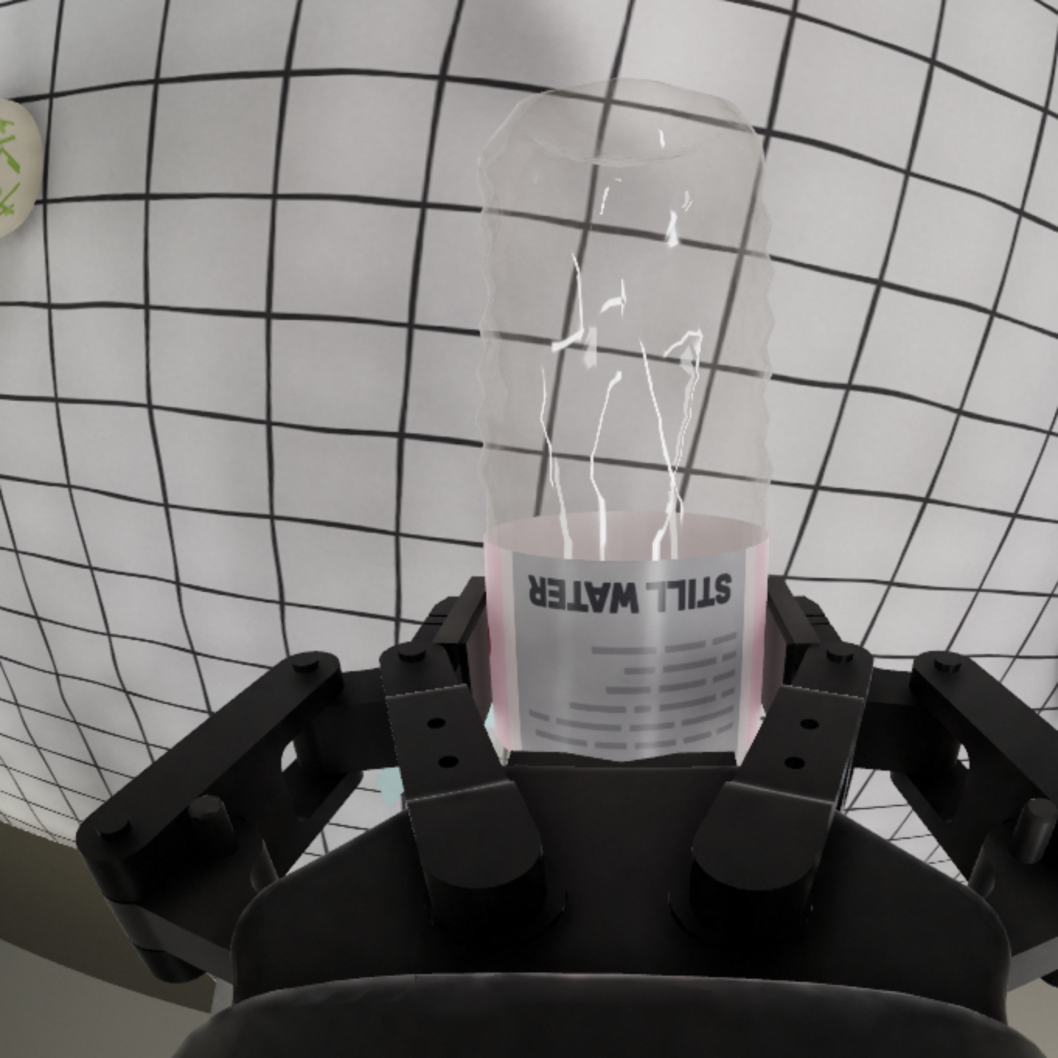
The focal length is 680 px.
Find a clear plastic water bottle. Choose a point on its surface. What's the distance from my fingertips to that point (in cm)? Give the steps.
Where the fingertips would meet: at (626, 620), depth ≈ 15.5 cm
Clear plastic water bottle: at (603, 246), depth ≈ 10.7 cm
Forward = object depth - fingertip depth = 10.7 - 15.5 = -4.8 cm
Right of the fingertips ≈ -0.4 cm
Down from the fingertips ≈ -7.0 cm
Total distance = sqrt(forward^2 + right^2 + down^2) = sqrt((-4.8)^2 + (-0.4)^2 + (-7.0)^2) = 8.5 cm
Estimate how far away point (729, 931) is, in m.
0.055
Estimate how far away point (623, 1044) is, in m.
0.023
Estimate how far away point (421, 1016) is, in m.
0.025
